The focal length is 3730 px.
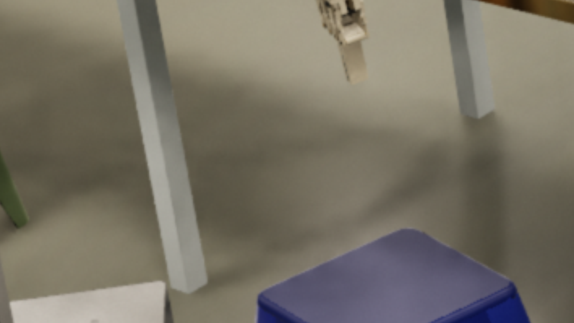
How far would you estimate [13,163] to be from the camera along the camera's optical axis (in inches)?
232.16

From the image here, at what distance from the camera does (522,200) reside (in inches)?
217.08

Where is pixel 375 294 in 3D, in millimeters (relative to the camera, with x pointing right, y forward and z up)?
(103, 4347, -155)

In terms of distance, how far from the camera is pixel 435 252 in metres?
4.418

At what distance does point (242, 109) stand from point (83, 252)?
484mm

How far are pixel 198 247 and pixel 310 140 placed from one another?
465 millimetres

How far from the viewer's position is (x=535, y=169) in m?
5.597

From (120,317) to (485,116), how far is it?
3.910 feet

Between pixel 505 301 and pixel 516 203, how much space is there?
120.7 centimetres

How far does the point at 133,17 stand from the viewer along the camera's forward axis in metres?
5.219

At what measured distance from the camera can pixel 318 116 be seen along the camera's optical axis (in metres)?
5.879

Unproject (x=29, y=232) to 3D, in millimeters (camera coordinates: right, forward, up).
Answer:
(-391, 5667, -109)

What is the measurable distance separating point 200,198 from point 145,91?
44.2cm

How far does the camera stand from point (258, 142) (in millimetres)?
5829

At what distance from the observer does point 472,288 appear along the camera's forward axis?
4325 millimetres

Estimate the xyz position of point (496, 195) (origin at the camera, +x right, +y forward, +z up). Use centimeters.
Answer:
(31.1, 554.1, -5.1)

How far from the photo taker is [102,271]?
5.515 m

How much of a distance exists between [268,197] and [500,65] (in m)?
0.512
